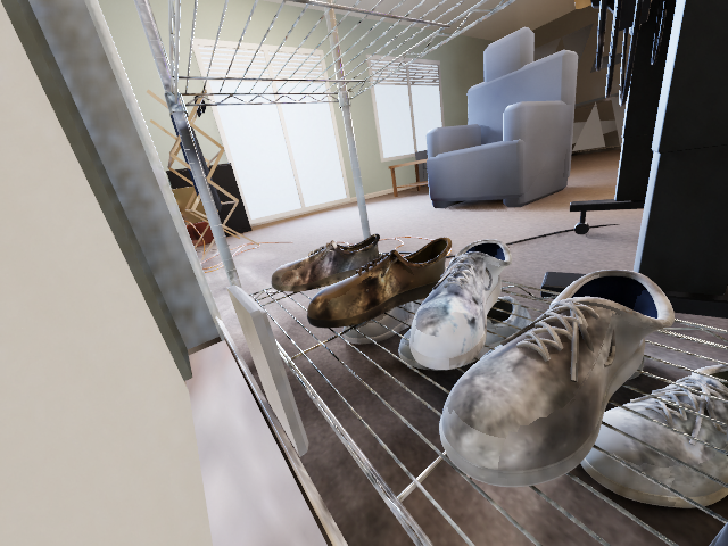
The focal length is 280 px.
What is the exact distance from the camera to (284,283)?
2.064 feet

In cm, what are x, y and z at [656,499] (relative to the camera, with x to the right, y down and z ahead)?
(30.4, 23.6, 28.9)

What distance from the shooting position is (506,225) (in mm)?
1469

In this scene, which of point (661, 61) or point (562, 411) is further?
point (661, 61)

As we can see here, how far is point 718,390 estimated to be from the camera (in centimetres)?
29.8

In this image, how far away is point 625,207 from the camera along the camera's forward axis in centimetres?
100.0

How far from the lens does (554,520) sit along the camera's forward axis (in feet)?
0.984

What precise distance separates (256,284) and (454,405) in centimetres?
118.4

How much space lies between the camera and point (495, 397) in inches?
8.10

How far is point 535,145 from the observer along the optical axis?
1748 millimetres

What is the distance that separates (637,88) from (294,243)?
1825 millimetres

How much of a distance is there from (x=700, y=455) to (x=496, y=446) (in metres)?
0.275

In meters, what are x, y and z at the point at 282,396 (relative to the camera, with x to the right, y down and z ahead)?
(-0.054, 0.082, 0.185)

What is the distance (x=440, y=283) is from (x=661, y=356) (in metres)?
0.442

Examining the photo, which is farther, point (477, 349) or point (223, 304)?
point (223, 304)

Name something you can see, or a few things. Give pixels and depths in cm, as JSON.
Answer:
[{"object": "brown shoe", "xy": [340, 304], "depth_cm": 43.6}, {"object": "pale grey shoe", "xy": [510, 422], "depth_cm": 19.2}, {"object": "wire shoe rack", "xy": [172, 100], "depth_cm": 51.4}]

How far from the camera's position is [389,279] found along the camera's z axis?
1.523 feet

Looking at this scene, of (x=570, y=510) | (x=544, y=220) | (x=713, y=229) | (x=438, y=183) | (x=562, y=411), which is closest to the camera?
(x=562, y=411)
